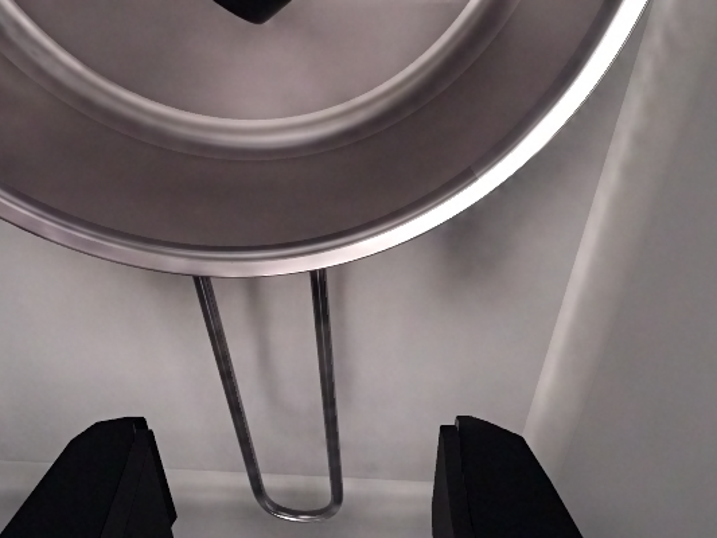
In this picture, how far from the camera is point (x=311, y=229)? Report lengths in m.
0.093 meters
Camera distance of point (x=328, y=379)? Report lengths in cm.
11.2 centimeters
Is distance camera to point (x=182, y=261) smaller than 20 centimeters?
yes
